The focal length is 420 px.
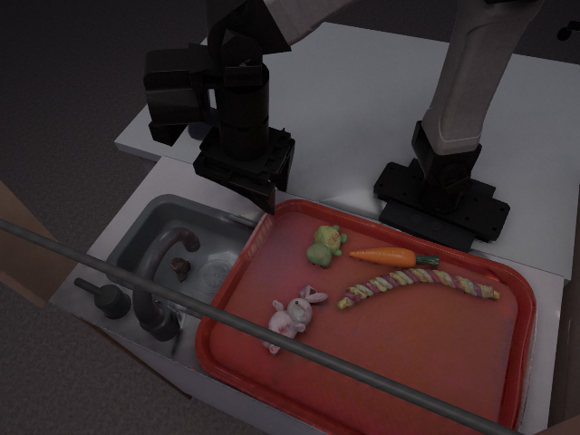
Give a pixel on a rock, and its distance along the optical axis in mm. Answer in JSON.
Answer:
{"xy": [177, 264], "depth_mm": 692}

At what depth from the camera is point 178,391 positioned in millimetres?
1150

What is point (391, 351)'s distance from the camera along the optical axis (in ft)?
1.808

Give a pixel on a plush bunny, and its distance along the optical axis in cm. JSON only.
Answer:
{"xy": [303, 317], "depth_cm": 55.0}

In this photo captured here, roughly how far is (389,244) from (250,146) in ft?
0.937

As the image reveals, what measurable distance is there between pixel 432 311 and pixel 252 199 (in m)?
0.290

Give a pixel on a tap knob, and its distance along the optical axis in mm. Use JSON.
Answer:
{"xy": [117, 309], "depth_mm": 598}

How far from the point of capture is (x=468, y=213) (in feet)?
2.095

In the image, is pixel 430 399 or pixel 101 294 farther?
pixel 101 294

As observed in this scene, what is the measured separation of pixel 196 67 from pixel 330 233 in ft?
1.043

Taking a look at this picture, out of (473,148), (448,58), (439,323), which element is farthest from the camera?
(439,323)

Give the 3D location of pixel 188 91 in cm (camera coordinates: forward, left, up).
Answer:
(40.6, 9.9, 12.1)

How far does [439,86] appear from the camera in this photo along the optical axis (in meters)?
0.486

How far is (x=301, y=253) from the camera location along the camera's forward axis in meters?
0.645

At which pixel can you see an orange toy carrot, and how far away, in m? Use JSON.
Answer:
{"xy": [401, 259], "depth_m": 0.598}

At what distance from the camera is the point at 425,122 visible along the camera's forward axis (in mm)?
542

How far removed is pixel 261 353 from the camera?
56.3 centimetres

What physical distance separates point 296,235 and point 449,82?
316mm

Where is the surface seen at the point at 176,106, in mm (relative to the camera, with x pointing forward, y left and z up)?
(409, 111, 108)

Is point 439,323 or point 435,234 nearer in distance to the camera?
point 439,323

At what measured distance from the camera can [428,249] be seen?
2.035 ft
